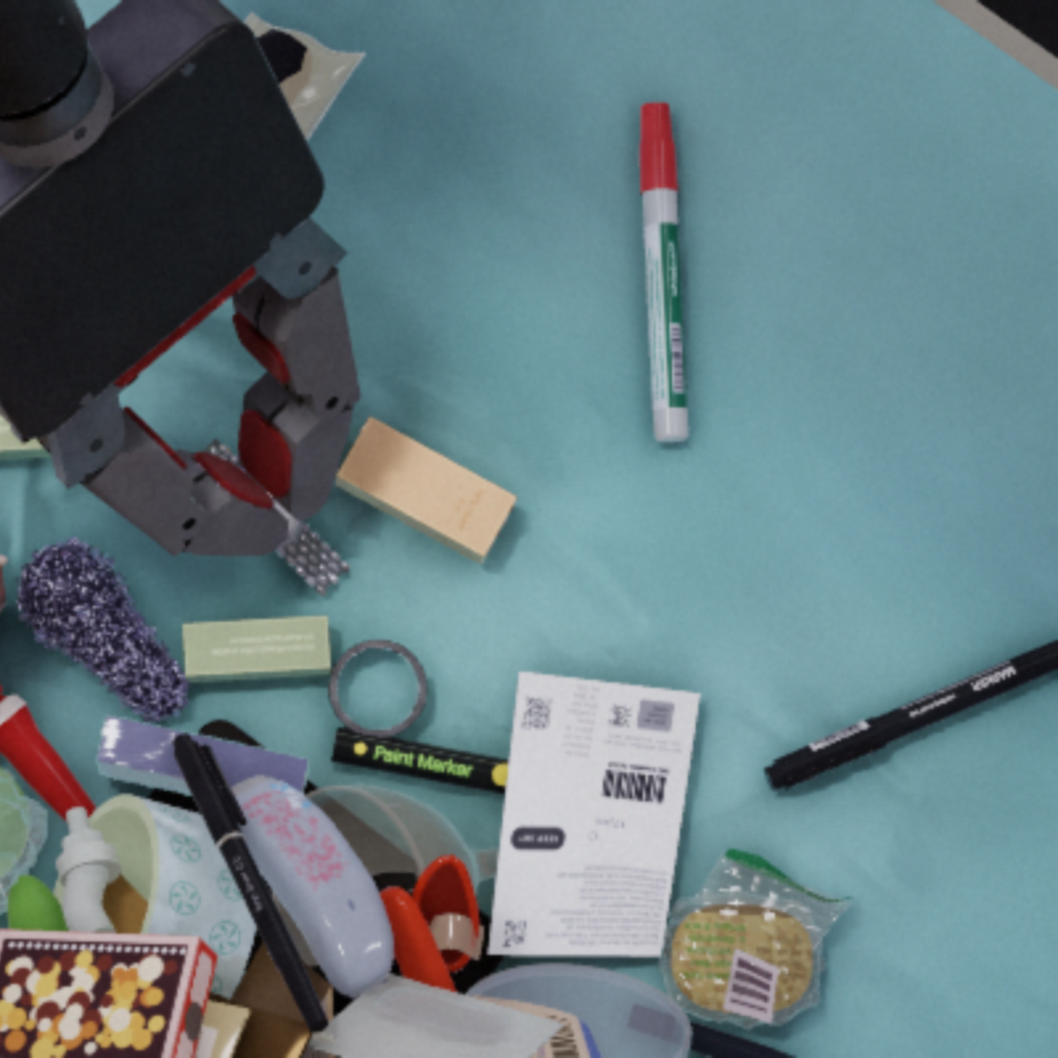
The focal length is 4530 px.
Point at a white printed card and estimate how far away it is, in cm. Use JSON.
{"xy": [612, 736], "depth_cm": 178.1}
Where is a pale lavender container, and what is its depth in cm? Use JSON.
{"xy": [276, 842], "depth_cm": 169.6}
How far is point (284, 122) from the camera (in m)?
1.594
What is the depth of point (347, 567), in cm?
180.2
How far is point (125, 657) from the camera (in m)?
1.777
